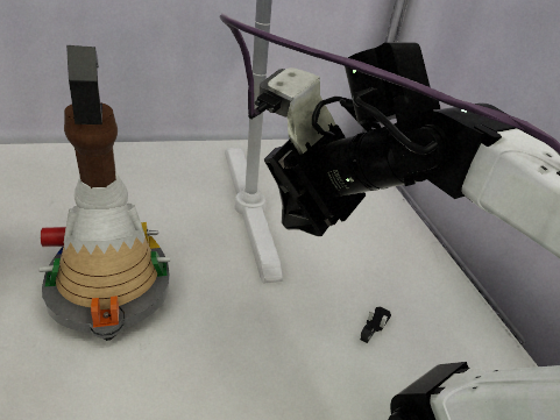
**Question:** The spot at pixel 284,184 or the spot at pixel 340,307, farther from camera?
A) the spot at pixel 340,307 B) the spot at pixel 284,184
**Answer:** A

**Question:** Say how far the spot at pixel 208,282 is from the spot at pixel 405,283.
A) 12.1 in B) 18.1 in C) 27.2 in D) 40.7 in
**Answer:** A

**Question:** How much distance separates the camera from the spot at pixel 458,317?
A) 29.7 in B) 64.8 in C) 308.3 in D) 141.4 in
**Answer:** A

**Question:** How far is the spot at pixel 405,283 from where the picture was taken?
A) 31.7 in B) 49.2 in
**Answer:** A

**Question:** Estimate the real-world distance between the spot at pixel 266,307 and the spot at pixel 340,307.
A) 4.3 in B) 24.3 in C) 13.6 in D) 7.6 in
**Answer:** A

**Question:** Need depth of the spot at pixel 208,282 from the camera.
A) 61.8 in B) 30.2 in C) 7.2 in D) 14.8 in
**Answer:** B

